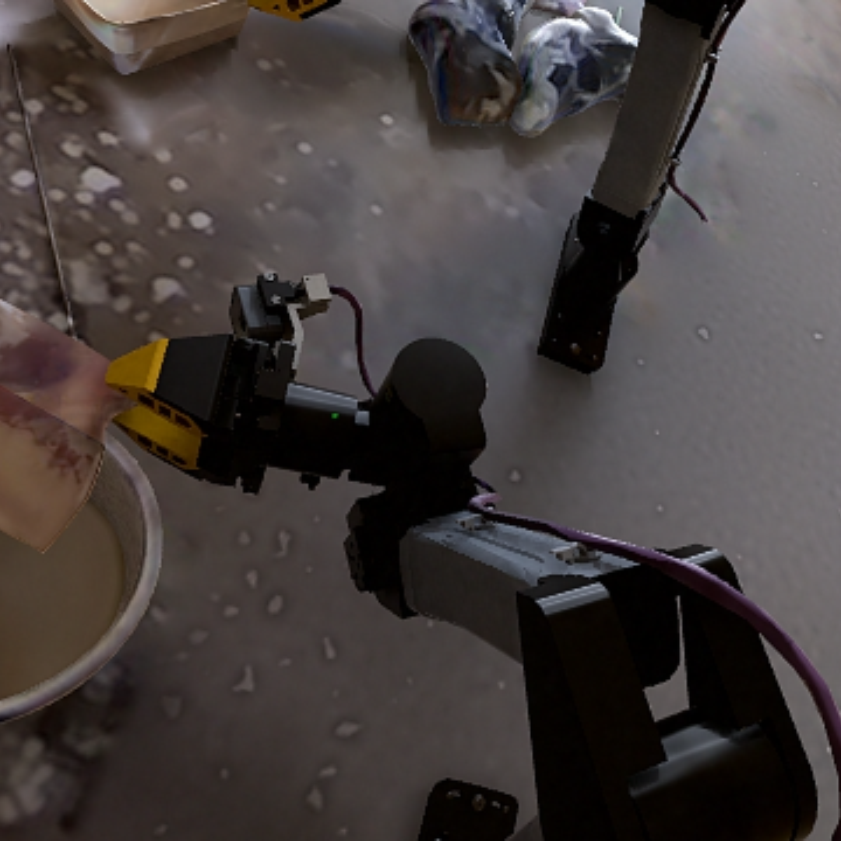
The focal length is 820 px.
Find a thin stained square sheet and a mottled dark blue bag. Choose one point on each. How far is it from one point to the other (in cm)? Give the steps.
Thin stained square sheet: at (15, 442), depth ≈ 45.9 cm
Mottled dark blue bag: at (575, 75), depth ≈ 98.3 cm
Offset in the image plane ≈ 53.8 cm
Depth offset = 98.3 - 45.9 = 52.4 cm
Distance = √(offset in the image plane² + depth offset²) = √(53.8² + 52.4²) = 75.1 cm
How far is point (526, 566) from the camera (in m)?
0.37
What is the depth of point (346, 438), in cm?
51.5
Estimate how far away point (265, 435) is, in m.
0.48
